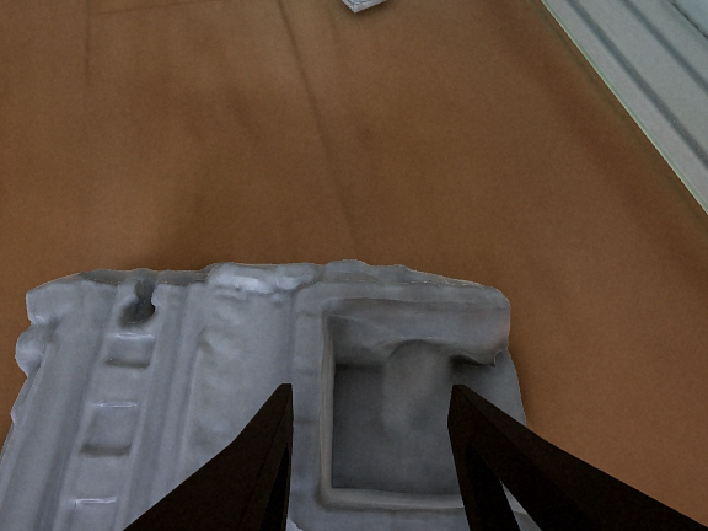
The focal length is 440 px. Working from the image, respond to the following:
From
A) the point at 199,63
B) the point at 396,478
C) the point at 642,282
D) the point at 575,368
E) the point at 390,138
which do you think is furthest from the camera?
the point at 199,63

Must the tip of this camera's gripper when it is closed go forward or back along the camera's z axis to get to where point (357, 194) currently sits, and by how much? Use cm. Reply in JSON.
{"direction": "forward", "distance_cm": 15.6}

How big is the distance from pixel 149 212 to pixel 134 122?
0.253 ft

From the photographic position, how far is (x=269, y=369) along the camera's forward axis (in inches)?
5.69

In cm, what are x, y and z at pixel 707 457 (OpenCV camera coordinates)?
(16.5, 9.0, 21.7)

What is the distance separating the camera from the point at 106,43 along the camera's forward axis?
12.68 inches

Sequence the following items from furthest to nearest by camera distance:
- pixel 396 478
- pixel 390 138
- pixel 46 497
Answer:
pixel 390 138
pixel 396 478
pixel 46 497

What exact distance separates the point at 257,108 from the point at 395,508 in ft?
0.864

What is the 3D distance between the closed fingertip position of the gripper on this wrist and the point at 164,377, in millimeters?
71

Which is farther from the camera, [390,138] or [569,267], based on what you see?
[390,138]

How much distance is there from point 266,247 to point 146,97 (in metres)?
0.152

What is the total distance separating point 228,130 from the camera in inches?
11.41

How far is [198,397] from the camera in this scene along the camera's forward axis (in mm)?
133

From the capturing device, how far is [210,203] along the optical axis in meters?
0.262

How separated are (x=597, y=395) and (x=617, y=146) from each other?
176mm

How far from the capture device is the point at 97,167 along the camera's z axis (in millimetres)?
267

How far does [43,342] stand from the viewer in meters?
0.137

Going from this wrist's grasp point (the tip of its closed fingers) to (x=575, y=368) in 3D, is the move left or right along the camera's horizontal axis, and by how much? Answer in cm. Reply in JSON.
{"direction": "right", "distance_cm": 10.9}

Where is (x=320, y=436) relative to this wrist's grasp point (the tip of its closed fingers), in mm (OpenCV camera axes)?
(-15, 16, 16)

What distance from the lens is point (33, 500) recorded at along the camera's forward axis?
0.389 feet

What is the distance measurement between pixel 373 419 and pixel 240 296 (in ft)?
0.275

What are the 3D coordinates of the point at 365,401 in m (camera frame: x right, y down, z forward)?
(0.005, 0.061, 0.196)

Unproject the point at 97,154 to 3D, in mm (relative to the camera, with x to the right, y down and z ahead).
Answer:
(-167, -72, 272)

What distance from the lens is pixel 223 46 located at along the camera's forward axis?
33.0 cm

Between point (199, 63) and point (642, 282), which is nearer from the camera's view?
point (642, 282)

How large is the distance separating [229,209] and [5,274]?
0.127 meters

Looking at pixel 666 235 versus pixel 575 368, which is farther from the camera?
pixel 666 235
